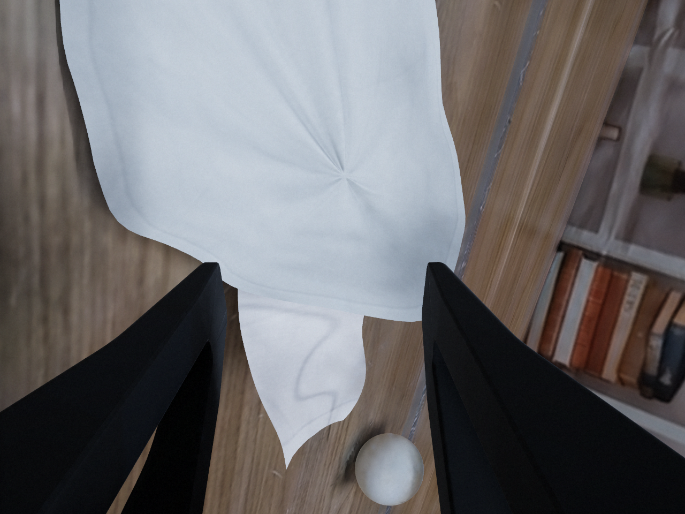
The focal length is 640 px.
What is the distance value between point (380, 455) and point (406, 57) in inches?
10.63

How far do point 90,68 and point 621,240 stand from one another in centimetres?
60.2

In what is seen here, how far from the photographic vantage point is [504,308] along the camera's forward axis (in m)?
0.620

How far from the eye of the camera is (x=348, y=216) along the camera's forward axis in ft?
0.915

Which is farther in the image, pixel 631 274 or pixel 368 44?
pixel 631 274

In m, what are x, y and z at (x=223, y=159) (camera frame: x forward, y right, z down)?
(0.210, -0.039, -0.032)

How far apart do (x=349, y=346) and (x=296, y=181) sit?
0.087 metres

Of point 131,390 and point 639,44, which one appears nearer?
point 131,390

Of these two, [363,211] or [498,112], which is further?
[498,112]

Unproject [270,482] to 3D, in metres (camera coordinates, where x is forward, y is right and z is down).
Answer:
(0.359, -0.041, 0.127)

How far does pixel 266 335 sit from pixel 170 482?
0.480ft

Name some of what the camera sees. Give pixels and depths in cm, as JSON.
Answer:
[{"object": "white ball", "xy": [391, 481], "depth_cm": 42.2}]

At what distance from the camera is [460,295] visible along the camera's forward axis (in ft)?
0.325

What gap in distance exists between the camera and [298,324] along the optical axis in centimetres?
26.5

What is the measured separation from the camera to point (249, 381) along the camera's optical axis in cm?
29.9

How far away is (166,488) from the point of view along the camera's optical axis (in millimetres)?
99

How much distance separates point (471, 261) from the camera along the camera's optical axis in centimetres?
48.7

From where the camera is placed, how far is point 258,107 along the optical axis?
0.220 metres
